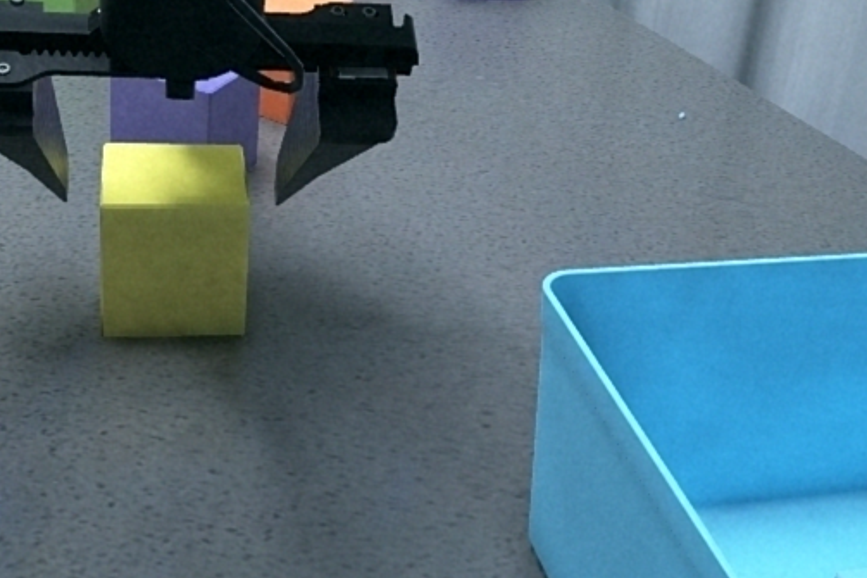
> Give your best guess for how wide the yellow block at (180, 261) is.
Looks like 5.6 centimeters.
